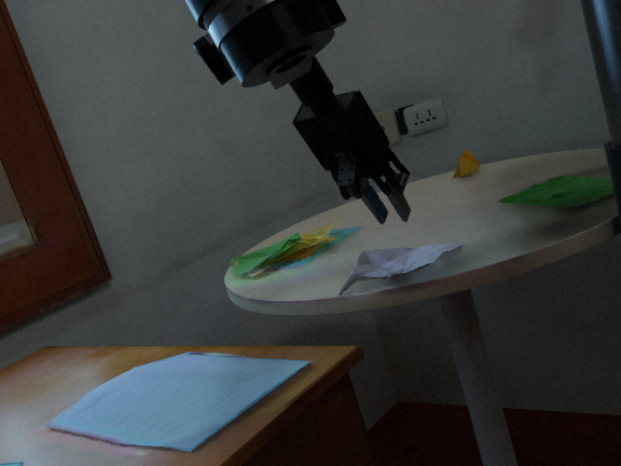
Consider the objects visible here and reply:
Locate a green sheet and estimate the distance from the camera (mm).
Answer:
(560, 186), 1282 mm

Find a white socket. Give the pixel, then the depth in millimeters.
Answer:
(438, 109), 1924 millimeters

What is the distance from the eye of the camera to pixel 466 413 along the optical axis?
7.084ft

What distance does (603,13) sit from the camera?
0.90m

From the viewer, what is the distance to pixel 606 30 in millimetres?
902

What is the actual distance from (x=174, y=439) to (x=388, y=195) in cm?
45.0

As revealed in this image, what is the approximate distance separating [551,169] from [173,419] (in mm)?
920

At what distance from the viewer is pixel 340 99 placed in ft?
3.17

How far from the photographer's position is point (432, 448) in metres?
2.03

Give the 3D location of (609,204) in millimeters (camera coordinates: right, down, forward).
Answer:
(440, -42, 1093)

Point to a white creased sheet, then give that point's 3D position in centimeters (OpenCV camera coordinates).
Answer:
(366, 263), at (8.3, 4.6, 111.7)

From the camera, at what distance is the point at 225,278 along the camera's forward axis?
136.1cm

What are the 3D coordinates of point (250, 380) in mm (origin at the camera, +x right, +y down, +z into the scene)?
(-73, 179, 906)

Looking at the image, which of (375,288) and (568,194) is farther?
(568,194)

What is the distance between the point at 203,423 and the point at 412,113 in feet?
4.34

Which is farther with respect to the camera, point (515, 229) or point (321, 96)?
point (515, 229)

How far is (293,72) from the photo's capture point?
543 mm

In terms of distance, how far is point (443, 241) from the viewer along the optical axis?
116.8cm

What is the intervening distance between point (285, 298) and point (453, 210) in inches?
15.86

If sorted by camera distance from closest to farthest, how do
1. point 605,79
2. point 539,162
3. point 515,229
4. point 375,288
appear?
point 605,79 < point 375,288 < point 515,229 < point 539,162
